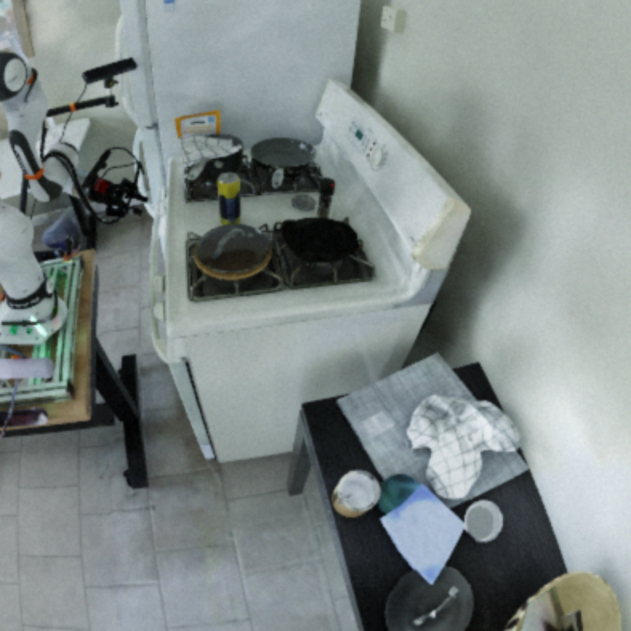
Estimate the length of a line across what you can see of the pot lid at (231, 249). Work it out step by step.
Actual size: about 16.6 cm
Edges: (196, 249), (269, 249)
Size in the image = 269 - 196 = 73 px
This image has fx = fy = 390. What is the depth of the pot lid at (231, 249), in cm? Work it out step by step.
Distance = focal length * actual size / size in the image = 390 * 16.6 / 73 = 88.7 cm
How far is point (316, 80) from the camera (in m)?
1.17
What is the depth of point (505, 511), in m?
0.68
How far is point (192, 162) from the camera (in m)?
1.02
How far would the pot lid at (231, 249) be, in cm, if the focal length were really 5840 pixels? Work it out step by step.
Distance = focal length * actual size / size in the image = 5840 * 16.6 / 73 = 1328.0 cm
